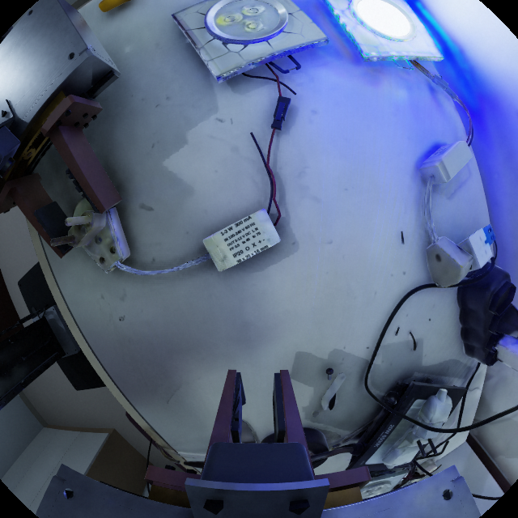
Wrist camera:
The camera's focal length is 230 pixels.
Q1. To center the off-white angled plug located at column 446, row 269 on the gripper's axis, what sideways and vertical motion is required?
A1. right by 0.127 metres; up by 0.057 metres

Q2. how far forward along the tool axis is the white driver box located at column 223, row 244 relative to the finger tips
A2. 0.035 metres

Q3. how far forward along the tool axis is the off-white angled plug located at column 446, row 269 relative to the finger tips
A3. 0.028 metres

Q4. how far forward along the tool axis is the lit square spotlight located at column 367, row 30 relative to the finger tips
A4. 0.062 metres

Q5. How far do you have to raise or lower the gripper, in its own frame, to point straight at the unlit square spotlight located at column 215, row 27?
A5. up by 0.216 metres

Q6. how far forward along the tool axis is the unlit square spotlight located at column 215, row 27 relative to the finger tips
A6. 0.057 metres

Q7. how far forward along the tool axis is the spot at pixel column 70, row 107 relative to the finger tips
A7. 0.011 metres

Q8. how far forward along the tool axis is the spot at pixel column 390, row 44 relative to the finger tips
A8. 0.059 metres

